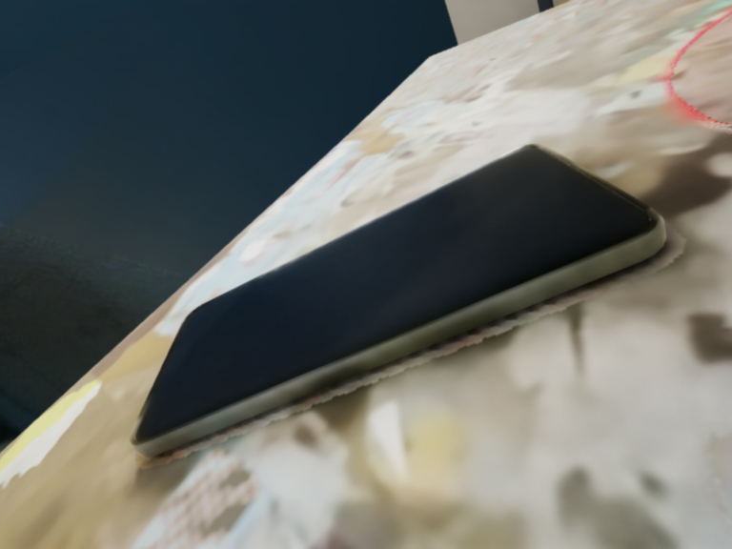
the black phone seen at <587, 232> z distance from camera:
10.8 cm.
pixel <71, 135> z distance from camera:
74.0 cm.
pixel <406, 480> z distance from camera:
8.5 cm.
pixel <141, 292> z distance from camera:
86.9 cm.
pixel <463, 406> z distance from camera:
9.3 cm.
